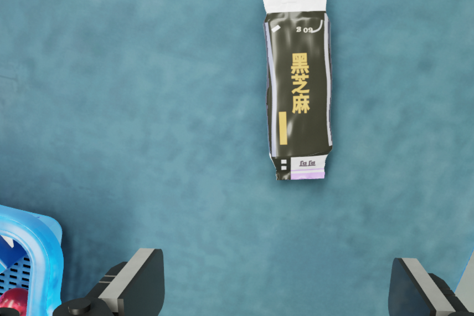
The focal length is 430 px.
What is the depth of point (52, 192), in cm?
39.7
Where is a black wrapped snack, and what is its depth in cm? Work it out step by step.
Position in the image: (288, 139)
Edge pixels: (266, 88), (332, 85)
Apparent size = √((332 - 266)² + (88 - 85)²) = 66 px
True size ≈ 5.2 cm
Distance from the camera = focal length × true size / apparent size = 430 × 5.2 / 66 = 33.9 cm
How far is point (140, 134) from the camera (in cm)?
38.1
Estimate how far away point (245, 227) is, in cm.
40.9
